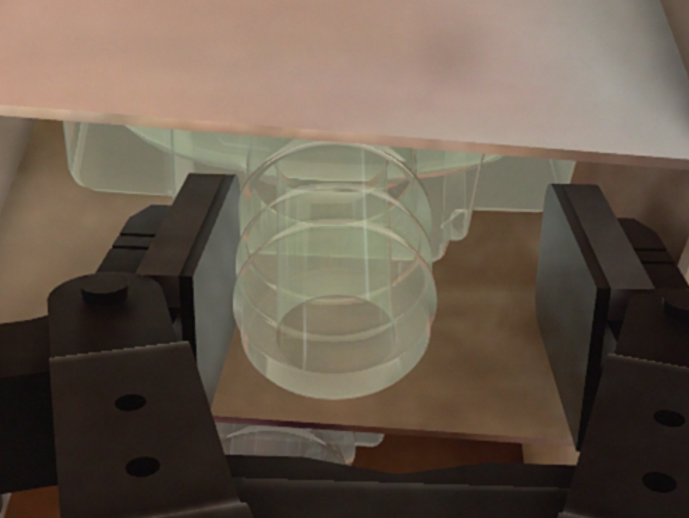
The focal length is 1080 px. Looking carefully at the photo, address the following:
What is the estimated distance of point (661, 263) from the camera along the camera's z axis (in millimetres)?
137

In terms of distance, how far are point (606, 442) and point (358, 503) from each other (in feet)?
0.065

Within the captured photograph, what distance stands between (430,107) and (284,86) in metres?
0.019

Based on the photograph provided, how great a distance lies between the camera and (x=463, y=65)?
5.68 inches

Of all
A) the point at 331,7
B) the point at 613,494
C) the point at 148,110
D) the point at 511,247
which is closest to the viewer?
the point at 613,494

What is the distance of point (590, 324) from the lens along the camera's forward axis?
0.123 metres

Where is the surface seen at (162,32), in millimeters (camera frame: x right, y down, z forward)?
(-24, -30, 144)

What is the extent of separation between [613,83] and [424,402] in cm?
6.0

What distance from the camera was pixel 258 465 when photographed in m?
0.091

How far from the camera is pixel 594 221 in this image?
138 mm

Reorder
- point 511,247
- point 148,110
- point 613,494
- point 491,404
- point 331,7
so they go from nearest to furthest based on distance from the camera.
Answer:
point 613,494
point 148,110
point 331,7
point 491,404
point 511,247

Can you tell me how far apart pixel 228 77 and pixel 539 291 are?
56mm

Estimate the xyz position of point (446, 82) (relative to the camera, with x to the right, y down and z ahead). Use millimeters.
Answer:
(13, -23, 141)

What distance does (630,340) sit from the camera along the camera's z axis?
0.107 metres

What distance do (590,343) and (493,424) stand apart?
5.1 centimetres

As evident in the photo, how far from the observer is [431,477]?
0.089 metres

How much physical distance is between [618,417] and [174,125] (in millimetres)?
69

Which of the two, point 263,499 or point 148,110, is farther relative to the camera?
point 148,110

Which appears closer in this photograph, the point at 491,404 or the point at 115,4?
the point at 115,4

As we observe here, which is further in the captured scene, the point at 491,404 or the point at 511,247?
the point at 511,247

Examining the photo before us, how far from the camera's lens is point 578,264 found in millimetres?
130

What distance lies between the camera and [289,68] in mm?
140

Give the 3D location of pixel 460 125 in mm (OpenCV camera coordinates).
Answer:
(15, -17, 134)
